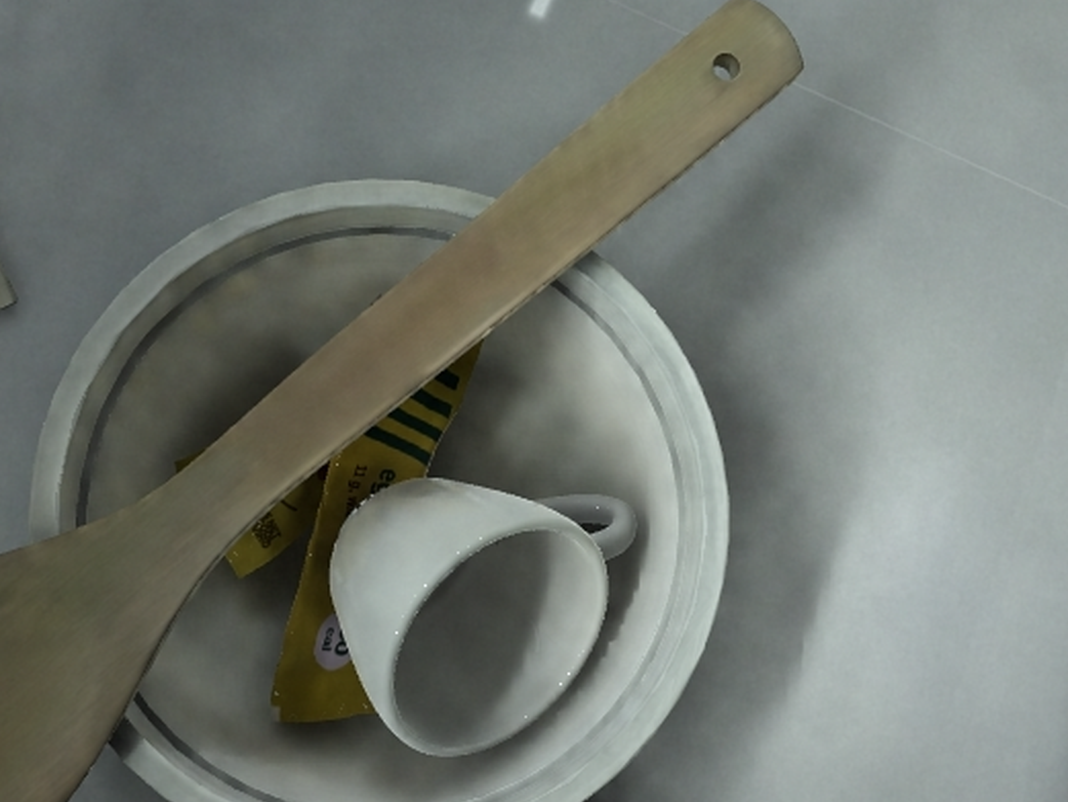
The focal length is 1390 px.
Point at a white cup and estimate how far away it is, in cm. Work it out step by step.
Position in the image: (447, 663)
Opposite edges: (461, 754), (489, 488)
Size in the image = √((489 - 461)² + (754 - 488)²) = 267 px
Physical size ≈ 6.3 cm
Depth = focal length · physical size / size in the image = 1390 · 6.3 / 267 = 32.8 cm
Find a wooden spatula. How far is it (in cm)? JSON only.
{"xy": [21, 667], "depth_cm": 28.9}
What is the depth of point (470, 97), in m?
0.39
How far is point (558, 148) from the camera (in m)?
0.32
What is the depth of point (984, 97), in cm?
41.3
